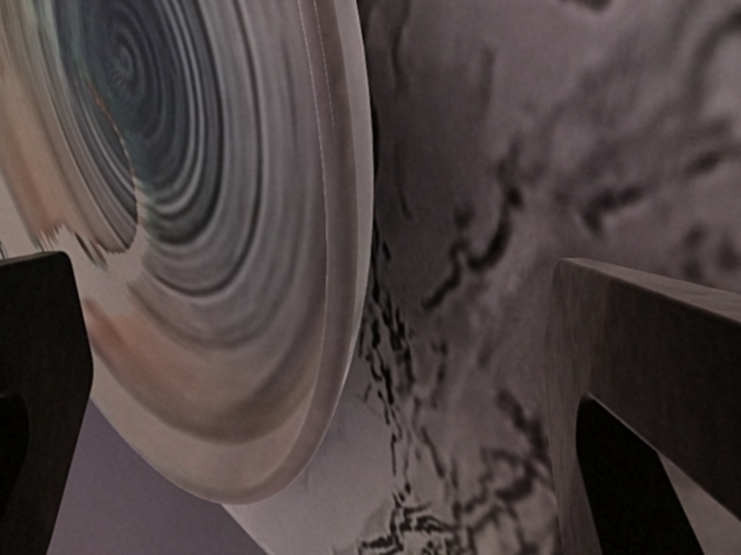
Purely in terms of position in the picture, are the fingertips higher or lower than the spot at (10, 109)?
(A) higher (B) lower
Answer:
B
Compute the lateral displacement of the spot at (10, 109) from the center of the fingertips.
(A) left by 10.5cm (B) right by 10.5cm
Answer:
A
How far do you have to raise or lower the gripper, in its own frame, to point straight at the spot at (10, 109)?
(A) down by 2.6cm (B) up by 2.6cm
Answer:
A
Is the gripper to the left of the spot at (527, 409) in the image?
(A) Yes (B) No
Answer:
A
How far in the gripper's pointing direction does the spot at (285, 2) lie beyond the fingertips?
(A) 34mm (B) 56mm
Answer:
B
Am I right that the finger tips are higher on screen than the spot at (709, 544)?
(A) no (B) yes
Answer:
B
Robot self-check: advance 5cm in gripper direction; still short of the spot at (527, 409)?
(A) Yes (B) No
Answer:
B
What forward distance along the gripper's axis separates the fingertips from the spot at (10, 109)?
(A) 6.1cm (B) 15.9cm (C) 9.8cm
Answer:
B
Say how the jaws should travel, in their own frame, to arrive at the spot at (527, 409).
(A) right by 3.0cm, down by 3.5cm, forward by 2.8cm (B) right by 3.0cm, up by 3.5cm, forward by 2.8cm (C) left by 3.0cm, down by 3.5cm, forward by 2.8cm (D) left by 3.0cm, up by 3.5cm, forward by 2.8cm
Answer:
A
